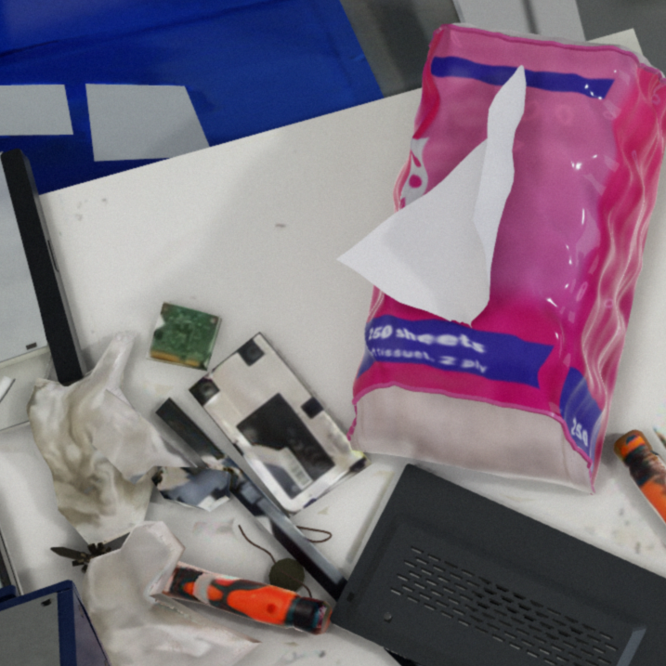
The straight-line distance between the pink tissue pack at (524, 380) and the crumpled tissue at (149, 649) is 19.7 cm.
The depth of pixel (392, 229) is 106.8 cm.
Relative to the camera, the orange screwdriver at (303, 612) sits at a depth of 112.2 cm.
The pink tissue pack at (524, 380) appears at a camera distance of 107.1 cm.
